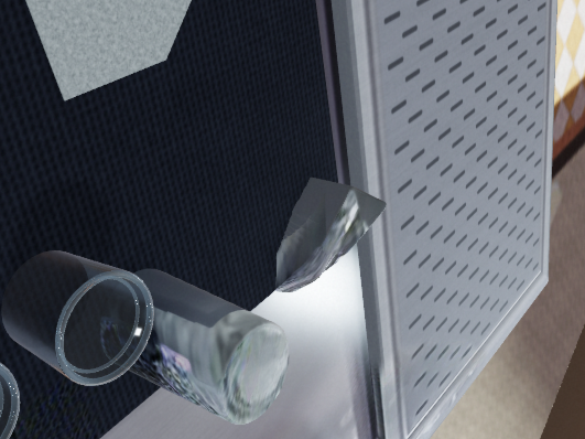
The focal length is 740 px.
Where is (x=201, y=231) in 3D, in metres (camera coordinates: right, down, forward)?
(-0.088, 0.011, 0.709)

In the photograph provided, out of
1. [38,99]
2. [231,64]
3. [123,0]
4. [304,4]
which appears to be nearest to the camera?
[38,99]

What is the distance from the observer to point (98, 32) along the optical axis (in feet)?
1.86

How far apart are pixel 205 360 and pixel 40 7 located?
28.5cm

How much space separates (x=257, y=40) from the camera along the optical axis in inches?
28.10

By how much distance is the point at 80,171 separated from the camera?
1.918ft

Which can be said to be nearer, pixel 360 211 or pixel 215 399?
pixel 215 399

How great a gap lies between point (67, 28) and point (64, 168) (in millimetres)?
106

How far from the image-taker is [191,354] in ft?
1.87

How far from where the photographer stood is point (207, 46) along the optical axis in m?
0.66

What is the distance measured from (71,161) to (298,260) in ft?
0.93

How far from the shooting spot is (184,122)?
2.171 feet

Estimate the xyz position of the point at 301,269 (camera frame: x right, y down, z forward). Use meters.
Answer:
(0.009, 0.052, 0.764)

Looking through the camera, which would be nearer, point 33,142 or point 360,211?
point 33,142

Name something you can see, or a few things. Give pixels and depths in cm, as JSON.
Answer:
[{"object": "clear glass", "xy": [106, 332], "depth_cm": 53.8}, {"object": "round glass", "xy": [220, 354], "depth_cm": 55.6}, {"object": "shiny grey block", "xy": [321, 206], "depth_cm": 79.8}]

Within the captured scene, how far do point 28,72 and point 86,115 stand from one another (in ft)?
0.20

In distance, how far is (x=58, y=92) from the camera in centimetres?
55.3

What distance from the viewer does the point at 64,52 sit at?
1.797 ft
